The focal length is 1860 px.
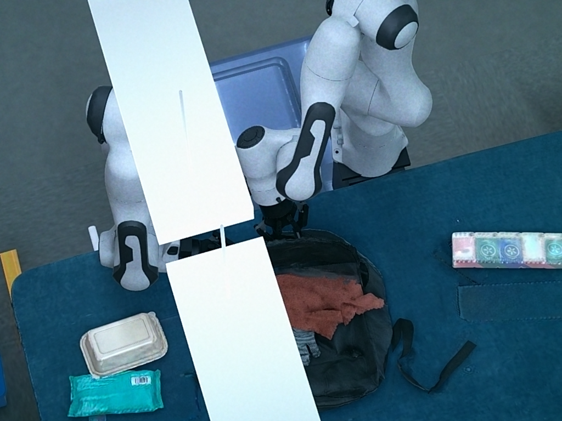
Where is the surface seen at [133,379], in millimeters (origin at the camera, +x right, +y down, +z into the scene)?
(-338, 387, 4266)

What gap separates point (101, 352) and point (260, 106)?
728 millimetres

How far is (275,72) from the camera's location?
454.8 cm

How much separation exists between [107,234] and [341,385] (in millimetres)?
633

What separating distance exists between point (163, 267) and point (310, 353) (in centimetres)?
39.4

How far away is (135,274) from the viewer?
4040 millimetres

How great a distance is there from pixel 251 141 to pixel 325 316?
1.529 ft

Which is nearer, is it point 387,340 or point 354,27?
point 354,27

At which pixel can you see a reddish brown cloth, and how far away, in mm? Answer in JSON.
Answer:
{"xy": [299, 299], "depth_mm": 4260}

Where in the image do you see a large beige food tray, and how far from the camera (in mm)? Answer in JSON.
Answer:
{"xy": [102, 343], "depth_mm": 4268}

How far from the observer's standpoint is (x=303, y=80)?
154.82 inches

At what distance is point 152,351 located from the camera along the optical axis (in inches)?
168.62

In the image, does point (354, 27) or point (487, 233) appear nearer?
point (354, 27)

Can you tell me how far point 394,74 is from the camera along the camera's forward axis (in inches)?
160.12

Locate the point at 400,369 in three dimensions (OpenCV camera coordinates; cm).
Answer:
(27.5, 36.6, 428.8)

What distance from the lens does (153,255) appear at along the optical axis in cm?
408.0

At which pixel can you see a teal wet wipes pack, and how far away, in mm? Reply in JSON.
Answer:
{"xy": [117, 399], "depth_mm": 4251}

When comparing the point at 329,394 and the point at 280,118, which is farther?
the point at 280,118

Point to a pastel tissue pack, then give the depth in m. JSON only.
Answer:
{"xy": [550, 244], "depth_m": 4.372}

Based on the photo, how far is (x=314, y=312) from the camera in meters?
4.246

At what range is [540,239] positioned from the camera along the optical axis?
4377 millimetres
